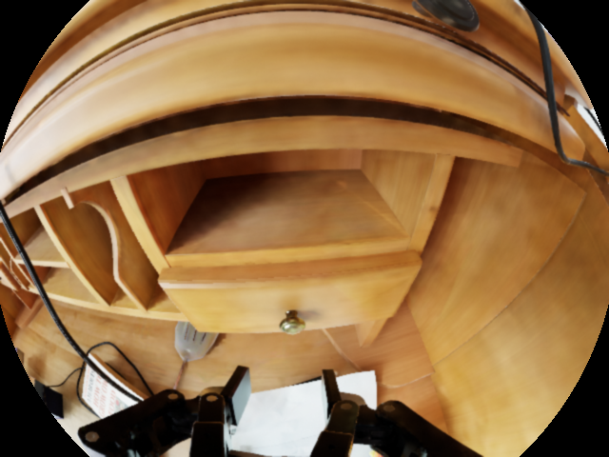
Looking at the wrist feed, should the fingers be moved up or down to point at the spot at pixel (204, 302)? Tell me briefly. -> The gripper should go up.
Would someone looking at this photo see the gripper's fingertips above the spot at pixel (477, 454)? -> Yes.
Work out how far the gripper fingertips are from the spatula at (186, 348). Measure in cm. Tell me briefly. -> approx 28.1 centimetres
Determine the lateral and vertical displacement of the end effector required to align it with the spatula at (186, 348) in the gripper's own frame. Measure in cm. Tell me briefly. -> Go 19.0 centimetres to the left and 8.5 centimetres down.
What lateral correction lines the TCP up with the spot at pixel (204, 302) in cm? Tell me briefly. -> Approximately 6.7 centimetres to the left.
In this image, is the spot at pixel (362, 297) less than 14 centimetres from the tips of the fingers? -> yes
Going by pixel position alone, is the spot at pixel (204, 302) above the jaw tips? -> Yes.
